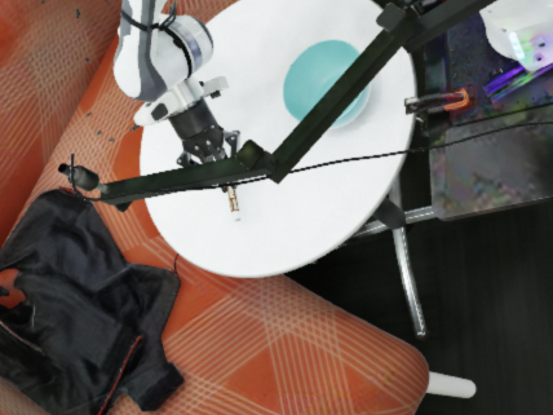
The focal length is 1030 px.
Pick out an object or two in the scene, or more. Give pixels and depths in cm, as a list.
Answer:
- dark jacket [52, 299]: 237.8 cm

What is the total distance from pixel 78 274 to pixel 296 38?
0.78m

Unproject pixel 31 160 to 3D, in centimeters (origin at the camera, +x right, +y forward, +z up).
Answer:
(-60.2, 258.5, 11.5)

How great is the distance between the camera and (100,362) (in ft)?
7.42

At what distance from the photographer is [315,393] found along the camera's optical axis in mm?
2044

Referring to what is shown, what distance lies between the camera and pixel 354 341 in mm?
2044

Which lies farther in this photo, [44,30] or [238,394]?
[44,30]

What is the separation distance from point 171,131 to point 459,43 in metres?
0.66

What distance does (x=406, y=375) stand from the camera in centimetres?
199.1

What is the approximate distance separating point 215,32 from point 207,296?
566mm

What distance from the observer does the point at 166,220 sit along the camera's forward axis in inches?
79.78

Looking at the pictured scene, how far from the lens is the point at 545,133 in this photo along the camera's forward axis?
62.40 inches

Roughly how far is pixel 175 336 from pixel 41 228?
1.509 ft

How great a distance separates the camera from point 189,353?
2224 millimetres

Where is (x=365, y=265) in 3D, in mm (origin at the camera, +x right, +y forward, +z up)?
(222, 2576, -146)

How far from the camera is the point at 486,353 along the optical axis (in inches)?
92.12

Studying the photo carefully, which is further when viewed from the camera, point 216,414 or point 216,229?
point 216,414

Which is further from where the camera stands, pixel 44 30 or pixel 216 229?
pixel 44 30
